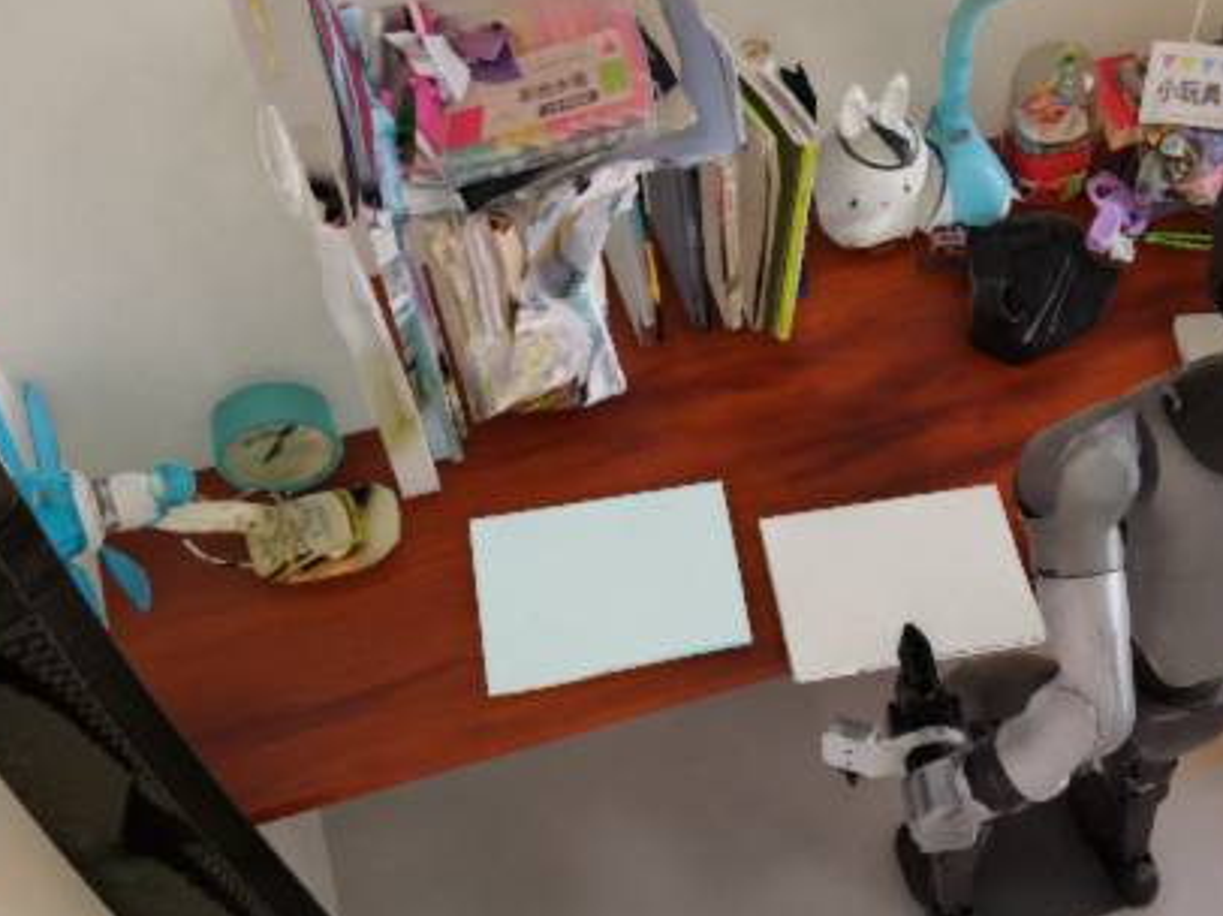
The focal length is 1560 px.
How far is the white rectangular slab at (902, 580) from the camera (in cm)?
145.9
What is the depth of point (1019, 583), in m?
1.437
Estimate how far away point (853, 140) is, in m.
1.534
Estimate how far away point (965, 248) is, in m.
1.643
